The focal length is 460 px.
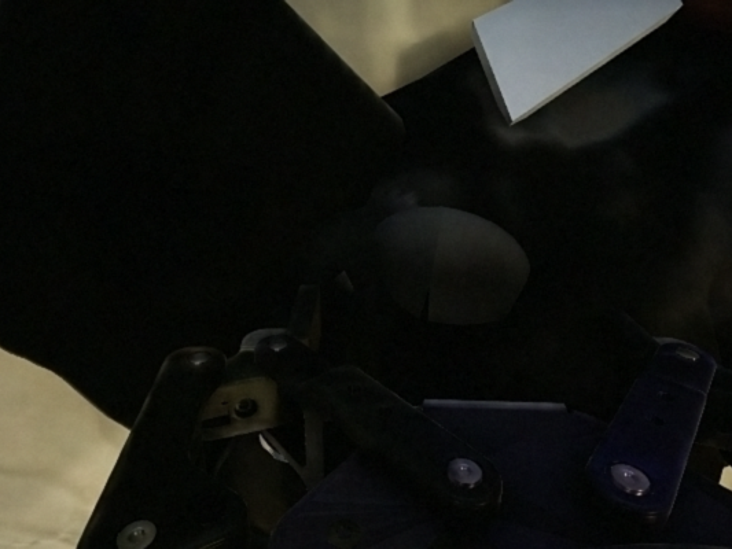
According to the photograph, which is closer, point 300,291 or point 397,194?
point 300,291

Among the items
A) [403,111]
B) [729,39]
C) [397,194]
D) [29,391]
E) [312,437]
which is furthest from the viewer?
[29,391]

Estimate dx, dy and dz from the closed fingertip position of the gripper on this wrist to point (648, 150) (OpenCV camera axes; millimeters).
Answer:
(99, -63, 39)

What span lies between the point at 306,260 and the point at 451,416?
86mm

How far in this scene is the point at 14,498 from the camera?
27.8 cm

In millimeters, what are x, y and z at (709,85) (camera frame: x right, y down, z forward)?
(158, -87, 222)

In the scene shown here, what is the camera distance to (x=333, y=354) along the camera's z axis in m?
0.180

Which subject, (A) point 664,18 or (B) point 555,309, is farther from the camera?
(A) point 664,18

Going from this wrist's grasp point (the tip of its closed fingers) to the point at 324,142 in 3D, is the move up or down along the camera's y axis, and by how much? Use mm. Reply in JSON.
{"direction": "up", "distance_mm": 53}

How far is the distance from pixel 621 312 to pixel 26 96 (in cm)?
17.7

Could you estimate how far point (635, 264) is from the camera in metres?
0.159

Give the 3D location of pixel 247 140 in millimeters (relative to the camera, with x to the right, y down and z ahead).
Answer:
(-37, -41, 141)

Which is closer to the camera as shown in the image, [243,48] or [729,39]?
[243,48]

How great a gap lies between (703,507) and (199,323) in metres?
0.143

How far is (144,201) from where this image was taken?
13.9 cm

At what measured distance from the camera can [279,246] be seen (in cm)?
16.2

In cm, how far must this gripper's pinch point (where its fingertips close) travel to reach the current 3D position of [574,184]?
7.3

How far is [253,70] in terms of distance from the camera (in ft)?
0.448

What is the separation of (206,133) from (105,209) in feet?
0.121

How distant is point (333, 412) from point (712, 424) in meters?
0.093

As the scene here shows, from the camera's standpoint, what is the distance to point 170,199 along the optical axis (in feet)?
0.472

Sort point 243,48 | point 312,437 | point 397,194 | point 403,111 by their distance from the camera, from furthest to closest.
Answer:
1. point 403,111
2. point 397,194
3. point 243,48
4. point 312,437

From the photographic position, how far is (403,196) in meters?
0.169

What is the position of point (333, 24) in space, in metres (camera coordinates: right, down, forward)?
(-0.016, -0.117, 0.216)

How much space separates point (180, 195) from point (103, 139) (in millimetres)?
27

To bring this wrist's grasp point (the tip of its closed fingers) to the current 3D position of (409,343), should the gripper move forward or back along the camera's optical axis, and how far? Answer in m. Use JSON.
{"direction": "back", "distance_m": 0.026}

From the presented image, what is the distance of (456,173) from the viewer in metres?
0.169
